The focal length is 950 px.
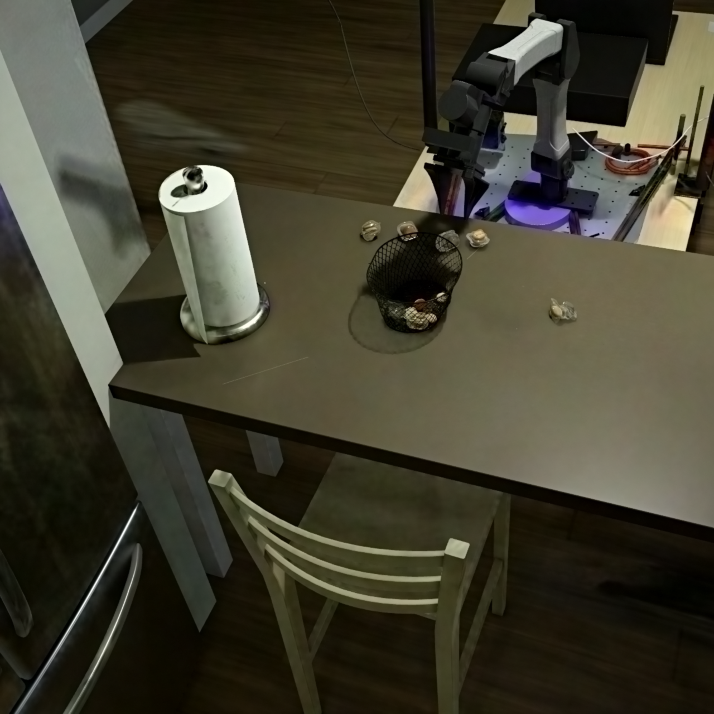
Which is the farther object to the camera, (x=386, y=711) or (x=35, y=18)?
(x=35, y=18)

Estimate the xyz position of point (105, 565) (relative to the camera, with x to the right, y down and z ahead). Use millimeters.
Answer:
(-479, 397, 1809)

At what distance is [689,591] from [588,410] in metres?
0.991

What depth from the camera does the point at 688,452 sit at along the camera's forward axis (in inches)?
61.83

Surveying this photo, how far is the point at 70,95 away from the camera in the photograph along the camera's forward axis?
2.583m

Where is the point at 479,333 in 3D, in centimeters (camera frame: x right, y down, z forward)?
(23.3, -4.4, 180.1)

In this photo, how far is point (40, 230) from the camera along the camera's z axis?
152.5 cm

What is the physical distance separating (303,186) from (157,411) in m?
1.864

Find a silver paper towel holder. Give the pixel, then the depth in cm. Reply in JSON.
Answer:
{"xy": [264, 312], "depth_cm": 187.0}

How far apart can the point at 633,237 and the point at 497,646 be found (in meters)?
1.038

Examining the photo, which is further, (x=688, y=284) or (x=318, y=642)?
(x=318, y=642)

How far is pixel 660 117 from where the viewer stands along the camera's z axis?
96.06 inches

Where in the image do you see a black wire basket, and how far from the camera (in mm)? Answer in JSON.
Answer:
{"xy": [398, 292], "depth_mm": 1895}

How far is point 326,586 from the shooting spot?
165.8cm

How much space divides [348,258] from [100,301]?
1.207 meters

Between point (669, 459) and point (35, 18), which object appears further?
point (35, 18)

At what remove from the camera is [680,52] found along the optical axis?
8.693ft

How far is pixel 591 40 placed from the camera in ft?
8.406

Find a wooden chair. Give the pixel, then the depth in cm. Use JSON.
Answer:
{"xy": [392, 563], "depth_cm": 148.3}

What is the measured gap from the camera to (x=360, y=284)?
6.322 feet

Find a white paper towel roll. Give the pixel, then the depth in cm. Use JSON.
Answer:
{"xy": [212, 229], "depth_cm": 167.5}
